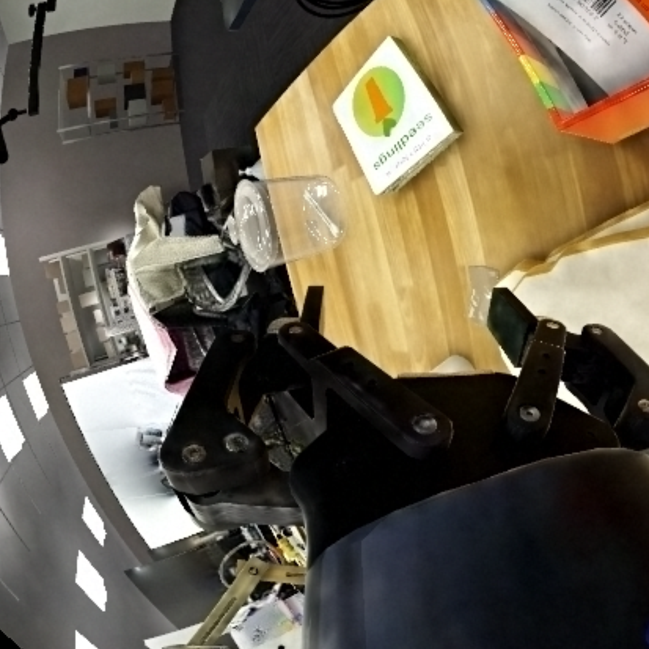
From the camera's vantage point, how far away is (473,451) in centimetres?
7.1

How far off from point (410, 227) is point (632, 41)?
0.224 m

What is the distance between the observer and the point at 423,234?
26.8 centimetres

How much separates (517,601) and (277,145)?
490 millimetres

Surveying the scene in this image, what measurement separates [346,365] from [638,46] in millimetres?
150

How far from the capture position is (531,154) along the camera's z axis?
16.5 centimetres

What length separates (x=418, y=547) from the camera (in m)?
0.036

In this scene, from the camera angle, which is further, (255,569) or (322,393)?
(255,569)

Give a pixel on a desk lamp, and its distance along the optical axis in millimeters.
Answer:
[241, 583], 426 millimeters

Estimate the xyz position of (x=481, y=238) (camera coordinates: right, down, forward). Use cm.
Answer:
(11.0, -5.8, 22.2)

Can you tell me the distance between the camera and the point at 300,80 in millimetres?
331

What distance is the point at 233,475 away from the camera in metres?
0.069

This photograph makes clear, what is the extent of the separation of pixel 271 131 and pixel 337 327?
28.4cm

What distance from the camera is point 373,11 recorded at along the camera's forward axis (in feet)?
0.686

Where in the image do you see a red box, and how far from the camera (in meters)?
[560,102], 0.080 meters

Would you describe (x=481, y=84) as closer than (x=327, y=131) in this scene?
Yes

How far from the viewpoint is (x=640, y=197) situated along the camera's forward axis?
12.0 cm

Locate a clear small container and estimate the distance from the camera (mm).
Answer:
(308,225), 316 mm

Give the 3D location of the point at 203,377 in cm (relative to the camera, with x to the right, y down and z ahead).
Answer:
(-3.3, 1.5, 9.2)
